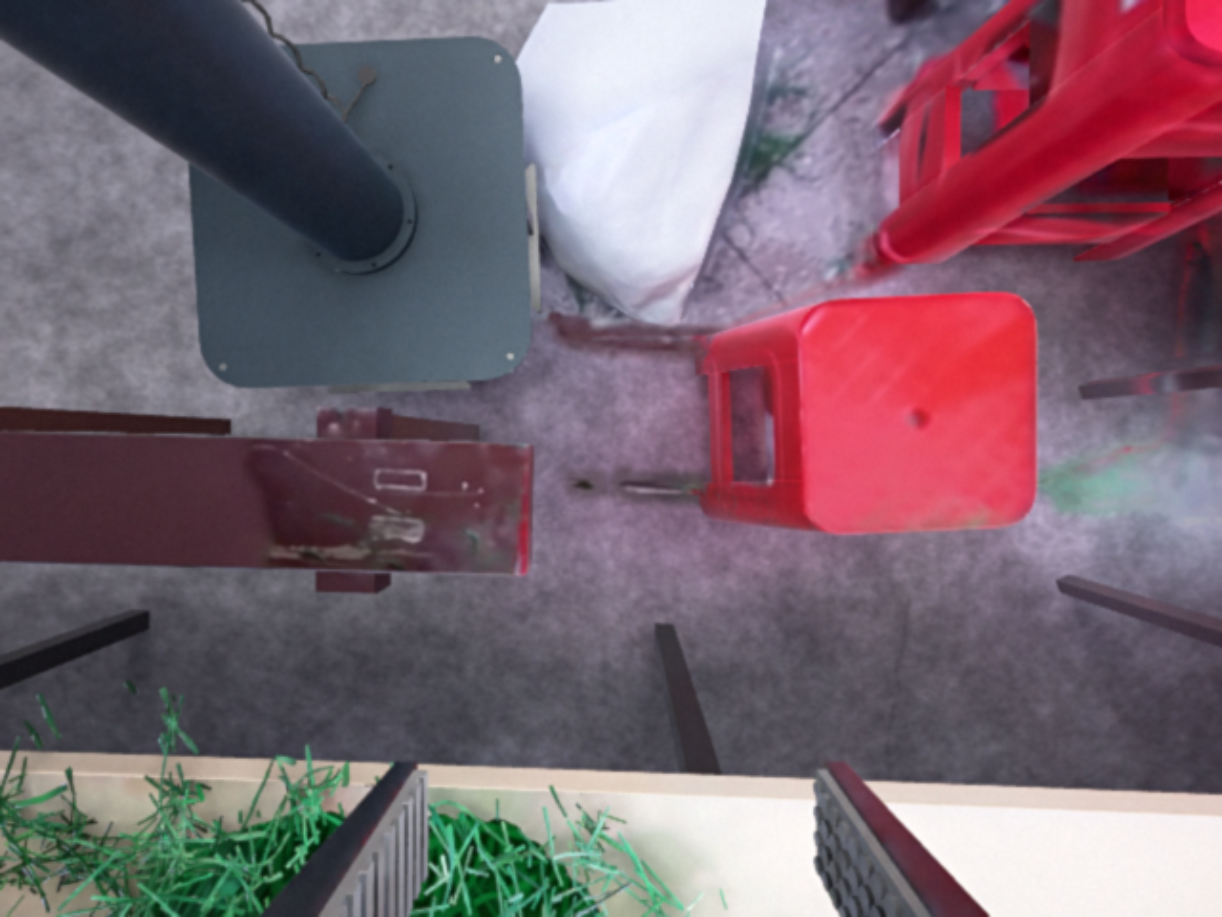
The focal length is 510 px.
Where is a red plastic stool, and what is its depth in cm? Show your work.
Pixel: (860, 428)
Edges: (864, 298), (871, 532)
Size in the image = sqrt((871 - 864)**2 + (532 - 298)**2) = 234 px
Physical size ~ 28.1 cm
Depth = focal length * physical size / size in the image = 510 * 28.1 / 234 = 61.2 cm
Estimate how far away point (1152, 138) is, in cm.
66.6
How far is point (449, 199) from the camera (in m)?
0.797
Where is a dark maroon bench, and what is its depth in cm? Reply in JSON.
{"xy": [56, 486], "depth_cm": 54.8}
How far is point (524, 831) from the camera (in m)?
0.290
